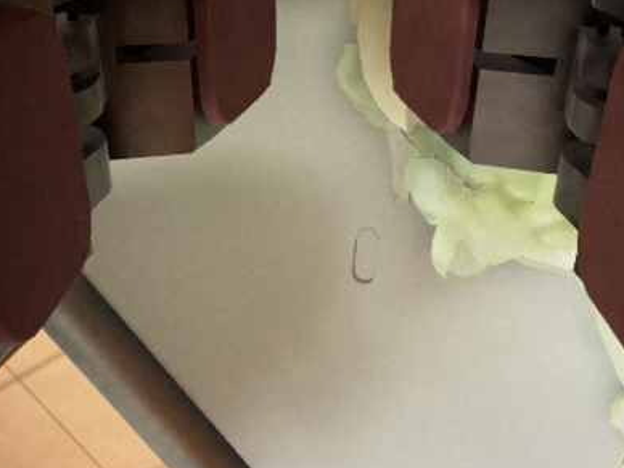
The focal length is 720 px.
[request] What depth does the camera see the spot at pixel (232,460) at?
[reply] 0.263 meters.
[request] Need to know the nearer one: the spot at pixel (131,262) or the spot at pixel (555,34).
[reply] The spot at pixel (555,34).
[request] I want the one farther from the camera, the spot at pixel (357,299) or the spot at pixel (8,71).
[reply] The spot at pixel (357,299).
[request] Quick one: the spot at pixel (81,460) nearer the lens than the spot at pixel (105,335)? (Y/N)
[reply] N.
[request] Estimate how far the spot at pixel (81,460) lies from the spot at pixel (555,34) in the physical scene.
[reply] 1.813 meters.
